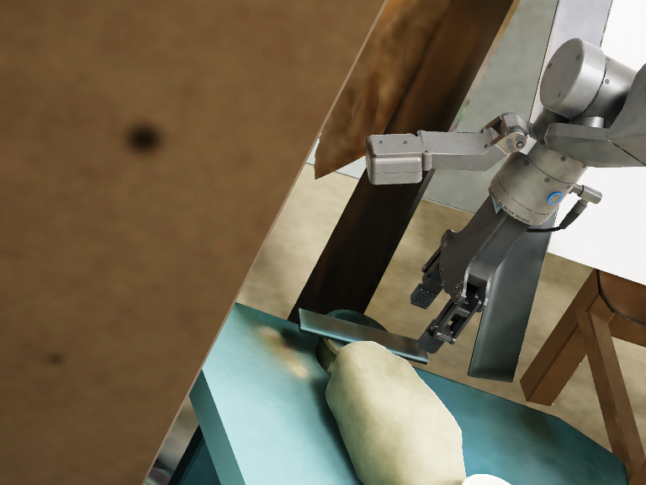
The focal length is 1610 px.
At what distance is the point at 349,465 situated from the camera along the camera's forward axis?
1.326 metres

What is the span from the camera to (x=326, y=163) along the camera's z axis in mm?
1826

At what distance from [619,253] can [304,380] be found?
319mm

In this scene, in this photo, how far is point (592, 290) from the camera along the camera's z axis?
1993 millimetres

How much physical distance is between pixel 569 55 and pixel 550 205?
126 mm

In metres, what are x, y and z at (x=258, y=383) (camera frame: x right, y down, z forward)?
(-0.054, 0.119, 1.360)

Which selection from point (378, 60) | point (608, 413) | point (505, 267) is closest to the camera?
point (505, 267)

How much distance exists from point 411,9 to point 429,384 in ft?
1.389

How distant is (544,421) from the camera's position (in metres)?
1.486

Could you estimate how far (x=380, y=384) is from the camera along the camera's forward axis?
1.303m

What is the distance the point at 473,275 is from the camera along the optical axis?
52.85 inches

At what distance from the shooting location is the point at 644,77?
1199mm

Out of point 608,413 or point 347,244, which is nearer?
point 347,244

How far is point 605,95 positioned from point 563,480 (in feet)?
1.231

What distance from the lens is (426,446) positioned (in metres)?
1.265

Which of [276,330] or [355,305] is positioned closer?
[276,330]

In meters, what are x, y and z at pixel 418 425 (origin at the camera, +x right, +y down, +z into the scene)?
(0.076, 0.145, 1.275)
